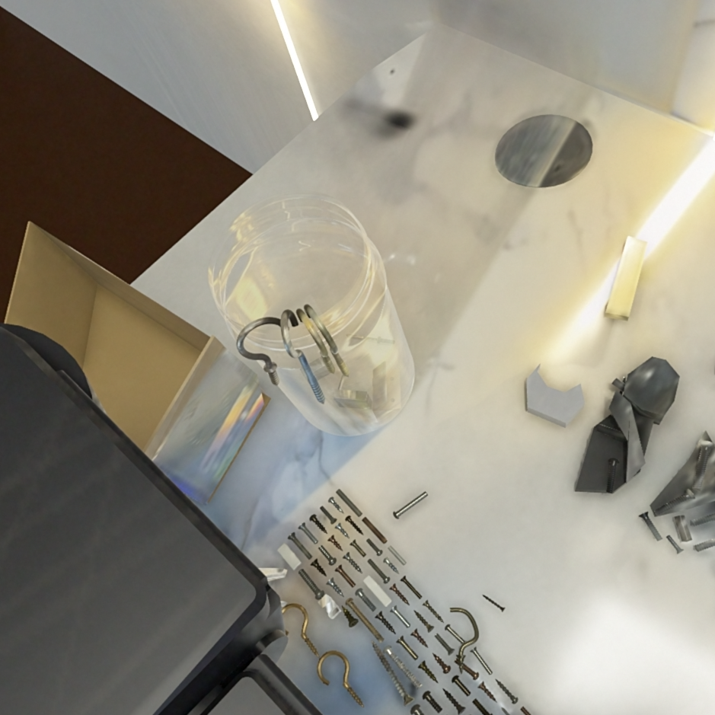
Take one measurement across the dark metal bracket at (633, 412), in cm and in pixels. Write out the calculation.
Physical size: about 11.2 cm
Edge pixels: (602, 492), (656, 358)
Apparent size = sqrt((656 - 602)^2 + (492 - 358)^2) = 144 px
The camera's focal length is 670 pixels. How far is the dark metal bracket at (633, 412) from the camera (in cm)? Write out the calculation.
Depth = focal length * physical size / apparent size = 670 * 11.2 / 144 = 52.1 cm
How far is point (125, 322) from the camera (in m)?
0.698
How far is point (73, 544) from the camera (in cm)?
20.3
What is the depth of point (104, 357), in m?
0.687
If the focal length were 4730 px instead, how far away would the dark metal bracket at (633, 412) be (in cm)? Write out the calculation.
Depth = focal length * physical size / apparent size = 4730 * 11.2 / 144 = 367.9 cm
